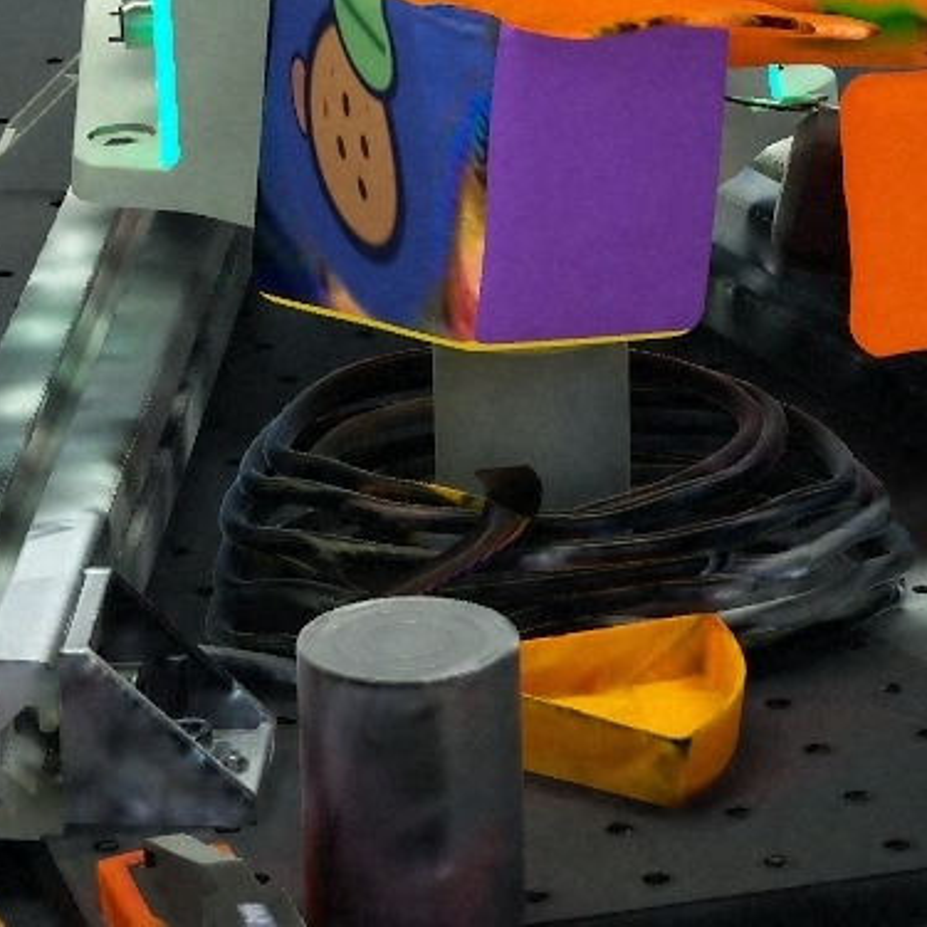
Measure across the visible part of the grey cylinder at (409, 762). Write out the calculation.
Real size ≈ 4.3 cm
Edge pixels: (299, 765), (521, 760)
Size in pixels = √((521 - 299)² + (765 - 760)²) = 222 px
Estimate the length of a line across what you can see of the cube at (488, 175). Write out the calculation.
Real size ≈ 10.0 cm
Edge pixels: (259, 148), (716, 203)
Size in pixels = √((716 - 259)² + (203 - 148)²) = 460 px
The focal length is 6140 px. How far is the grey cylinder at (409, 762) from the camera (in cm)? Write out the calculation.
Depth = focal length · real size / size in pixels = 6140 · 4.3 / 222 = 118.9 cm
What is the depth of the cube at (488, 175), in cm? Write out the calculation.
Depth = focal length · real size / size in pixels = 6140 · 10.0 / 460 = 133.5 cm
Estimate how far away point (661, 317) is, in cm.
133.1
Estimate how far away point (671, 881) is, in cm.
122.7
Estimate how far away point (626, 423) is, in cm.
135.9
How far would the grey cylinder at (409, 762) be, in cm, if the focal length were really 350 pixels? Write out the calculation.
Depth = focal length · real size / size in pixels = 350 · 4.3 / 222 = 6.8 cm
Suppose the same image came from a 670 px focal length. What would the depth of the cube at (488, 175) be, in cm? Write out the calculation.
Depth = focal length · real size / size in pixels = 670 · 10.0 / 460 = 14.6 cm
